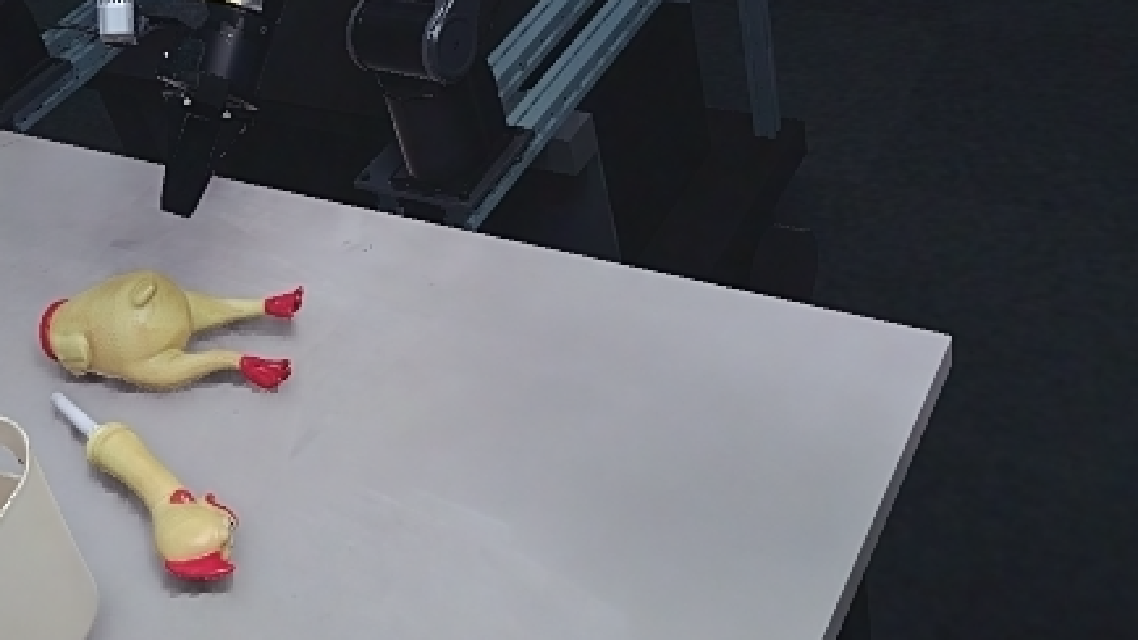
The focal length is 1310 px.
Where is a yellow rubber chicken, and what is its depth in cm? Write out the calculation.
Pixel: (137, 316)
Endpoints: (163, 388), (174, 281)
Apparent size = sqrt((174 - 163)^2 + (388 - 281)^2) = 108 px
True size ≈ 8.4 cm
Distance from the camera = focal length * true size / apparent size = 1310 * 8.4 / 108 = 101.9 cm
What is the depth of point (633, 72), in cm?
166.4
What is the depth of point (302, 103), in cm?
134.5
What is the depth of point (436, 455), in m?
0.89
